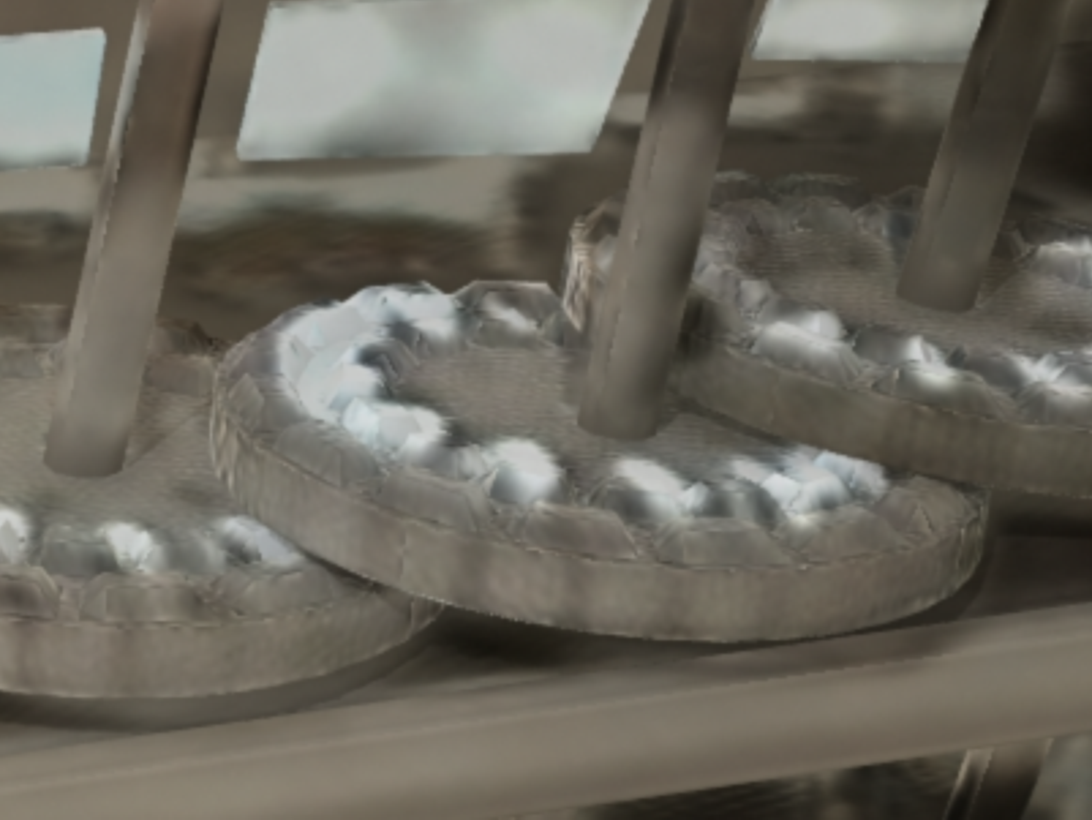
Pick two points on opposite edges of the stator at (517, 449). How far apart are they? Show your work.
True size: about 12.7 cm
Edge pixels: (220, 365), (969, 579)
Size in the image = sqrt((969 - 220)^2 + (579 - 365)^2) = 779 px
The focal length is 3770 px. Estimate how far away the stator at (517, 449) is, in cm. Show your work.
Distance = focal length * true size / size in the image = 3770 * 12.7 / 779 = 61.5 cm
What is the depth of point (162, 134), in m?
0.60
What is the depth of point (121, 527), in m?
0.61
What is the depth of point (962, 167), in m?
0.66
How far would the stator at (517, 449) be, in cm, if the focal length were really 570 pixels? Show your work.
Distance = focal length * true size / size in the image = 570 * 12.7 / 779 = 9.3 cm
